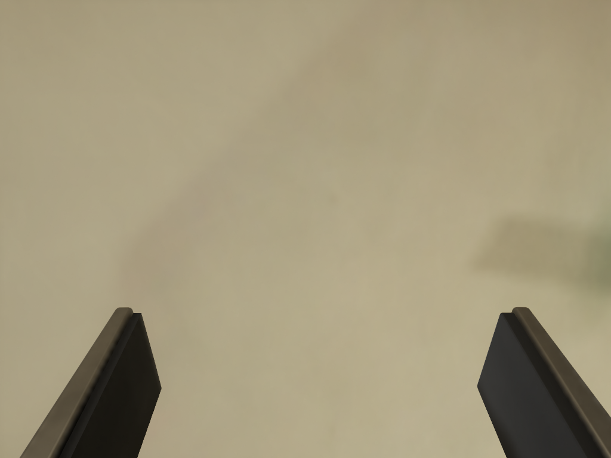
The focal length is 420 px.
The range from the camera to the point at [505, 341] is 10.1 centimetres.
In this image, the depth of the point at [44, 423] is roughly 7.6 centimetres.
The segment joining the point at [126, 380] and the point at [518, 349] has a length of 8.9 centimetres.
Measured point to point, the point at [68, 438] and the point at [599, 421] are 9.6 centimetres apart.
